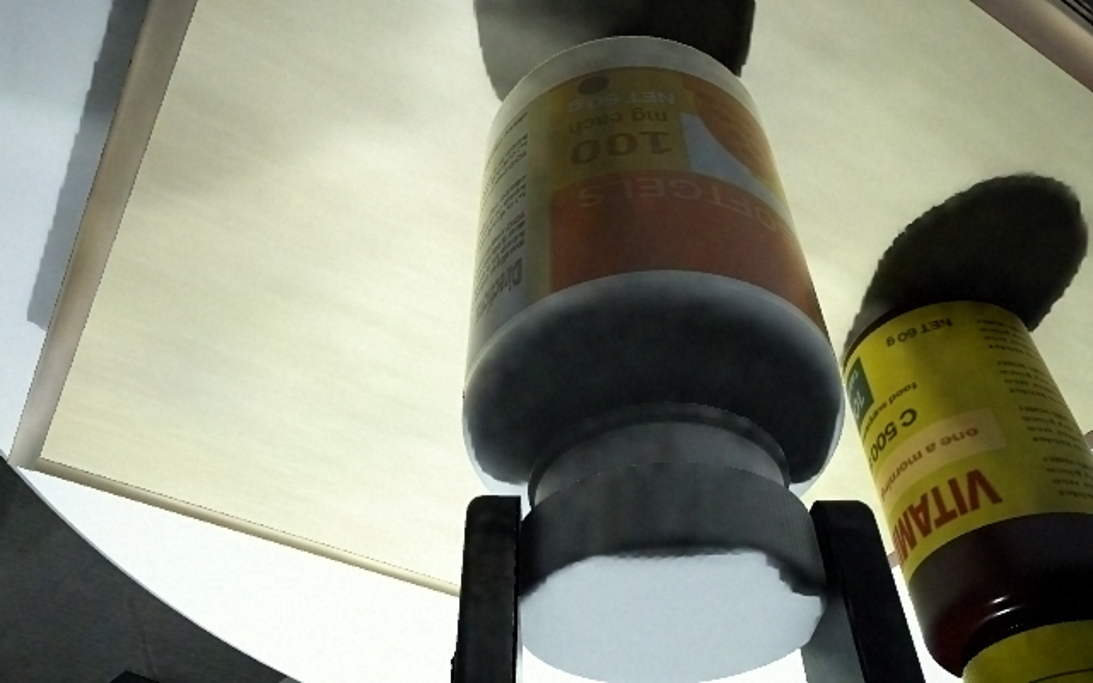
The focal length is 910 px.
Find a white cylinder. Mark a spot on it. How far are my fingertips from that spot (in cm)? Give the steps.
Where the fingertips would meet: at (660, 532), depth: about 12.4 cm
White cylinder: at (707, 605), depth: about 11.1 cm
Ahead = object depth - fingertip depth = 11.1 - 12.4 = -1.3 cm
Right of the fingertips: about 0.4 cm
Down from the fingertips: about 0.6 cm
Distance = sqrt(ahead^2 + right^2 + down^2) = sqrt((-1.3)^2 + 0.4^2 + 0.6^2) = 1.5 cm
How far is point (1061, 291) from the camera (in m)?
0.249
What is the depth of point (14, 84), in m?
0.265
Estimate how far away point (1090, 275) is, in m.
0.245
